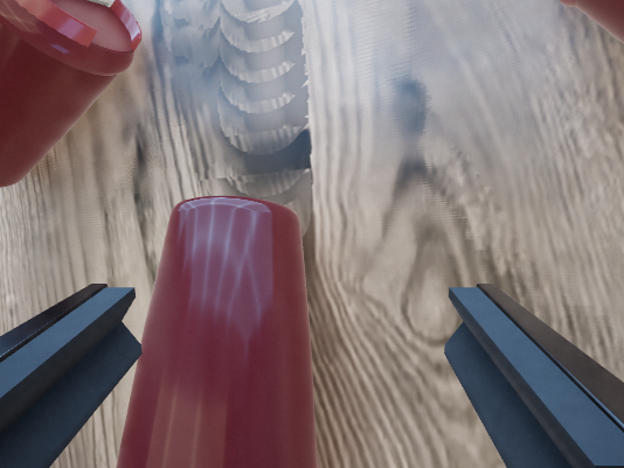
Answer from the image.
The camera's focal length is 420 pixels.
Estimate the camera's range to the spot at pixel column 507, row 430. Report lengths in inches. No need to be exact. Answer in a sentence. The spot at pixel column 507, row 430 has a depth from the camera of 3 inches.
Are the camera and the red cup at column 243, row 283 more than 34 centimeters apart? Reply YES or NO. NO
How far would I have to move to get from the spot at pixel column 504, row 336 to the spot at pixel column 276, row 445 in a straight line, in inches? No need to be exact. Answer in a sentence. Measured point to point, the spot at pixel column 504, row 336 and the spot at pixel column 276, row 445 are 4 inches apart.
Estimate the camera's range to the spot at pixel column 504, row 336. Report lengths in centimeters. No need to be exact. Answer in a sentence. The distance from the camera to the spot at pixel column 504, row 336 is 8 centimeters.
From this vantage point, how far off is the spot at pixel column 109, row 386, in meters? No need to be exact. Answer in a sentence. Looking through the camera, the spot at pixel column 109, row 386 is about 0.10 meters away.
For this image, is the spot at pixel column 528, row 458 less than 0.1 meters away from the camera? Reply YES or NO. YES
